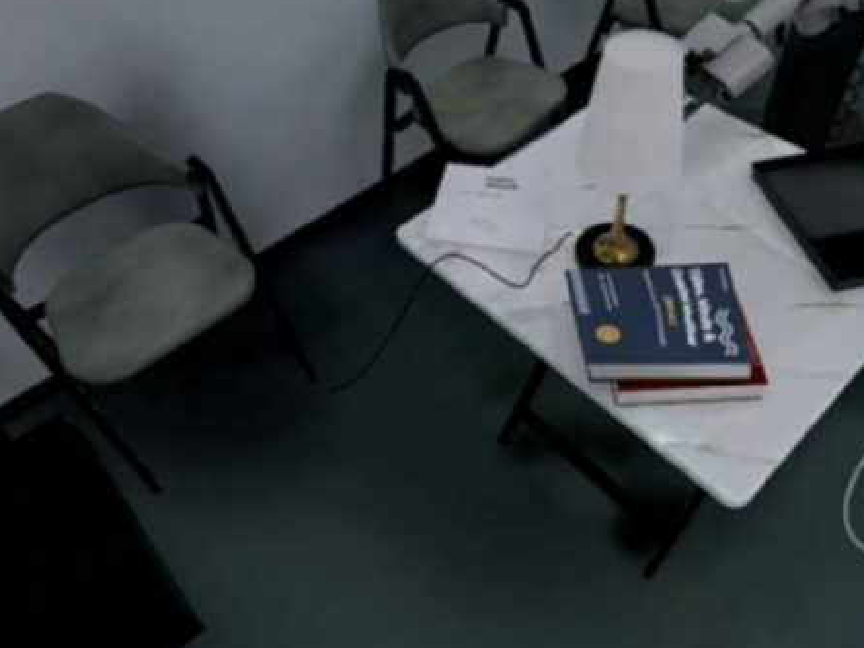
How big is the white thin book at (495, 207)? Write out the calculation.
Physical size ≈ 20.9 cm
Opposite edges: (435, 199), (547, 215)
Size in pixels = √((547 - 435)² + (215 - 199)²) = 113 px
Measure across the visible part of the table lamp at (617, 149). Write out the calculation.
Physical size ≈ 14.4 cm
Opposite edges: (577, 149), (682, 149)
Size in pixels = 682 - 577 = 105 px
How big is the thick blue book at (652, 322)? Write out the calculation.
Physical size ≈ 23.1 cm
Opposite edges: (577, 326), (742, 319)
Size in pixels = √((742 - 577)² + (326 - 319)²) = 165 px
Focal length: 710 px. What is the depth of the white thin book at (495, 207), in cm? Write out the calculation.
Distance = focal length × physical size / size in pixels = 710 × 20.9 / 113 = 131.3 cm
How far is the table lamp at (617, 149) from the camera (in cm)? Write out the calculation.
Distance = focal length × physical size / size in pixels = 710 × 14.4 / 105 = 97.4 cm
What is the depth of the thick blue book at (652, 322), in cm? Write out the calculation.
Distance = focal length × physical size / size in pixels = 710 × 23.1 / 165 = 99.4 cm
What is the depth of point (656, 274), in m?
1.059
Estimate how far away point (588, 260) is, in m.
1.165
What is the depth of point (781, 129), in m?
1.834
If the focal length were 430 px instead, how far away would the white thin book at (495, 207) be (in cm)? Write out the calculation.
Distance = focal length × physical size / size in pixels = 430 × 20.9 / 113 = 79.5 cm
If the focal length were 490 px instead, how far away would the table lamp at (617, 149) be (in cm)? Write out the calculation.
Distance = focal length × physical size / size in pixels = 490 × 14.4 / 105 = 67.2 cm
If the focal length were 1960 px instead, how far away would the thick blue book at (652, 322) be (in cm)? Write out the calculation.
Distance = focal length × physical size / size in pixels = 1960 × 23.1 / 165 = 274.4 cm
